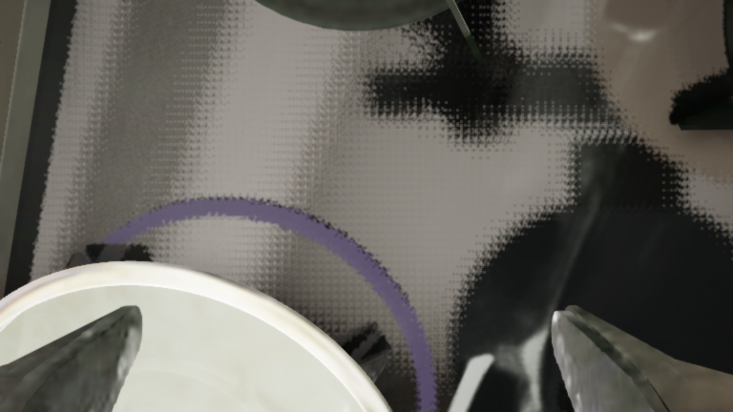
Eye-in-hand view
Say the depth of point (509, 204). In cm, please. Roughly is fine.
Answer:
29
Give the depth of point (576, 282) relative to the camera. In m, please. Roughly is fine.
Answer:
0.29
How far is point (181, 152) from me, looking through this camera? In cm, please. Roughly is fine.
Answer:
30
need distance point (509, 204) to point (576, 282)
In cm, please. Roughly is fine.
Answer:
4
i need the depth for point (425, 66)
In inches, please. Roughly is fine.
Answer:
11
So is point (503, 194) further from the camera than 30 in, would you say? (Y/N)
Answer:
N
